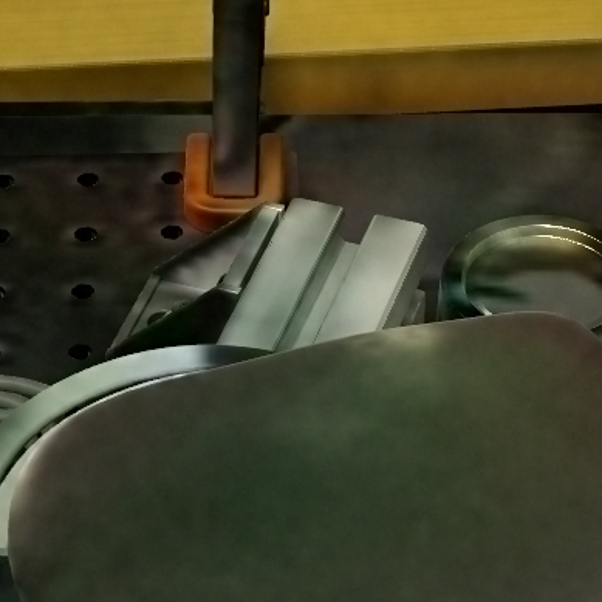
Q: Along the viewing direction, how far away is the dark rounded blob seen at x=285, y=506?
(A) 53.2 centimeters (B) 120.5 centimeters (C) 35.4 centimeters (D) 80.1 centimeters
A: (A)
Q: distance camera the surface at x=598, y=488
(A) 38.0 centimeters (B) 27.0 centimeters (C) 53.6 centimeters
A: (C)
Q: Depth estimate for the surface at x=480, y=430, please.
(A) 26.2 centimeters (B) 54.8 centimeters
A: (B)
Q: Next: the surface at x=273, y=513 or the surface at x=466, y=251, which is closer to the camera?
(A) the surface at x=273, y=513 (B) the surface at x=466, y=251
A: (A)
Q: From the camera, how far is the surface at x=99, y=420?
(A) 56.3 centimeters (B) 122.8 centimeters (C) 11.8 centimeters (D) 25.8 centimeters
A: (A)
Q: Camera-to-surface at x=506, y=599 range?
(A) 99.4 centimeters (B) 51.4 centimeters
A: (B)
